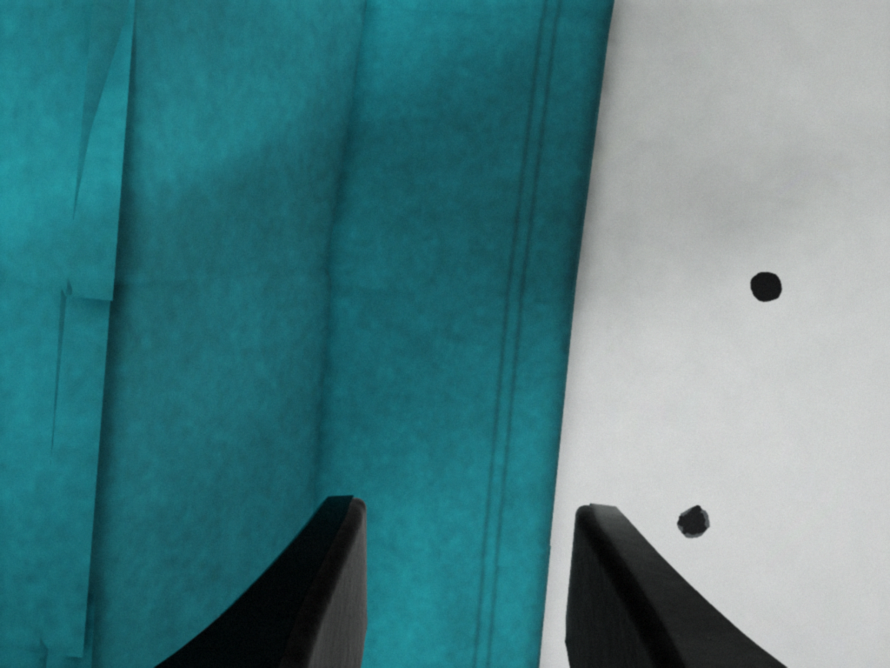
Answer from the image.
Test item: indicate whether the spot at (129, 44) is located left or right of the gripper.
The answer is left.

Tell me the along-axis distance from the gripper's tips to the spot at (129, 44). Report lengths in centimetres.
That'd be 6.7 centimetres.

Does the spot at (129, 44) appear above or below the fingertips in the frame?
The spot at (129, 44) appears above the fingertips in the frame.

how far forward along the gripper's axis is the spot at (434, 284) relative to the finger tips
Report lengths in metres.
0.111 metres more.

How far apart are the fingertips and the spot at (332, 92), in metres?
Around 0.134 metres, I'd say.

